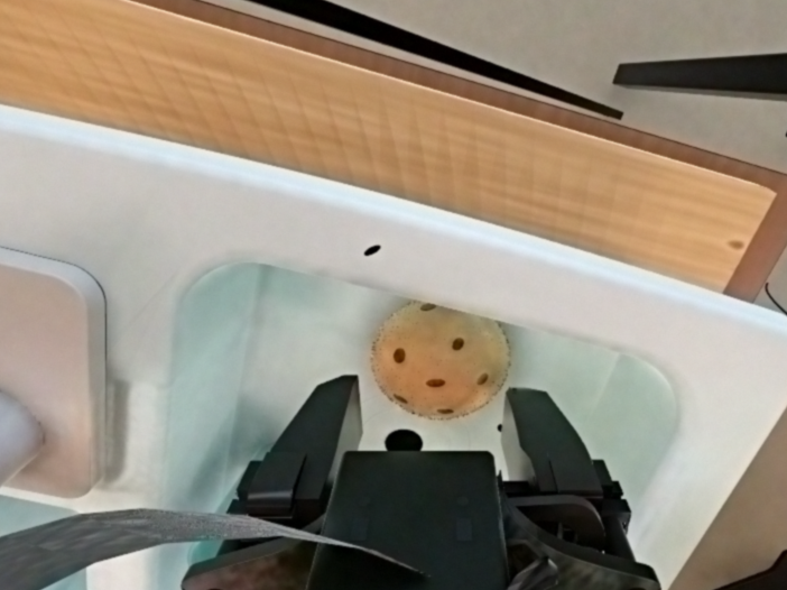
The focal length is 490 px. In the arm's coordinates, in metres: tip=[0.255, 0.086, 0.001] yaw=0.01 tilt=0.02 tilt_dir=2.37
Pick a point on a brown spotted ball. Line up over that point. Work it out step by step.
Brown spotted ball: at (452, 371)
Where the gripper would land: (432, 380)
Offset right in the image ≈ 0.007 m
Offset up in the image ≈ 0.004 m
Image right, in the arm's axes = (cos(yaw), sin(yaw)) = (cos(0.01), sin(0.01)) = (1.000, 0.010)
Image up, in the arm's axes = (-sin(yaw), cos(yaw)) = (-0.010, 1.000)
Move = offset right * image right + offset up * image up = 0.007 * (1.000, 0.010) + 0.004 * (-0.010, 1.000) = (0.007, 0.004) m
Goal = tip + move = (0.255, 0.086) + (0.007, 0.004) = (0.262, 0.090) m
Distance to move = sqrt(0.007^2 + 0.004^2) = 0.008 m
Lined up before moving (within 0.02 m)? 0.008 < 0.02, so yes
